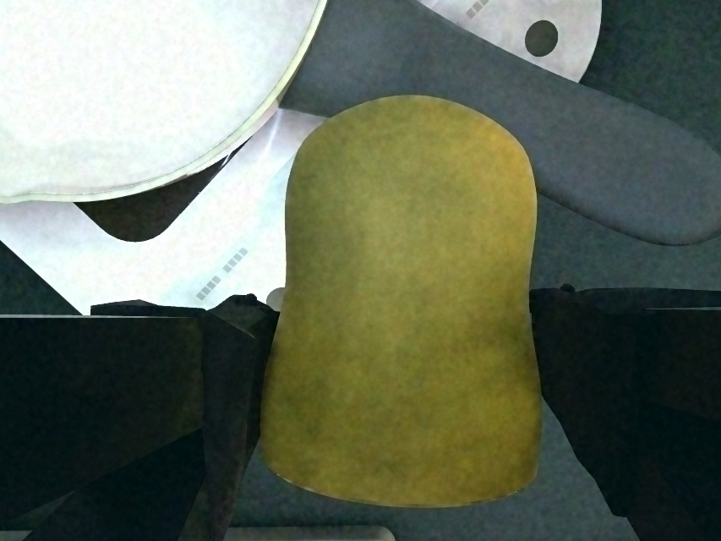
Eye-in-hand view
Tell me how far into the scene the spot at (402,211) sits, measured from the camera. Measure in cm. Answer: That's 7.1 cm.
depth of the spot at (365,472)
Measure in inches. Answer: About 2.8 in from the camera.
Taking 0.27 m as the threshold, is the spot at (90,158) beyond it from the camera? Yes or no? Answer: No.
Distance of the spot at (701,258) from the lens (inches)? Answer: Estimated at 8.4 in.
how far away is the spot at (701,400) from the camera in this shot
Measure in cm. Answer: I'd estimate 6.1 cm.
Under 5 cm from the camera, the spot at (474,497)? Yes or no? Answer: No.
